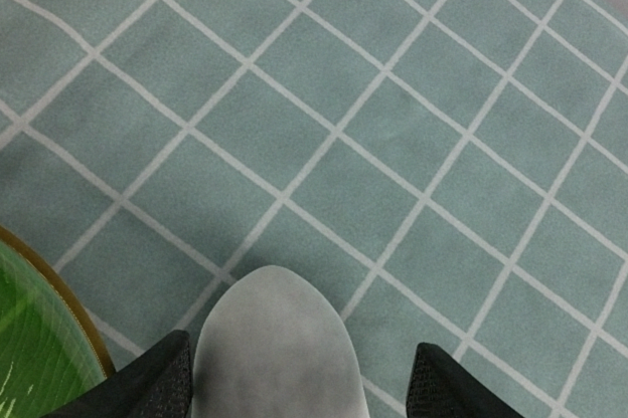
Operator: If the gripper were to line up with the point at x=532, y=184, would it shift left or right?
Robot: Right
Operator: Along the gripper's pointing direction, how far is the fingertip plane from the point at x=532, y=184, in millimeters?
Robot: 91 mm
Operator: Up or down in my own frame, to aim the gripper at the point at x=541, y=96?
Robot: Up
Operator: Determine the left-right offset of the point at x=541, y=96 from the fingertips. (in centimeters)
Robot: Right 11.4 cm
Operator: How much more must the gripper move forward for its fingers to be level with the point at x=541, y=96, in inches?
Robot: 4.6 in
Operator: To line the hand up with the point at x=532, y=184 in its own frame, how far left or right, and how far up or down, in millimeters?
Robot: Right 105 mm; up 33 mm
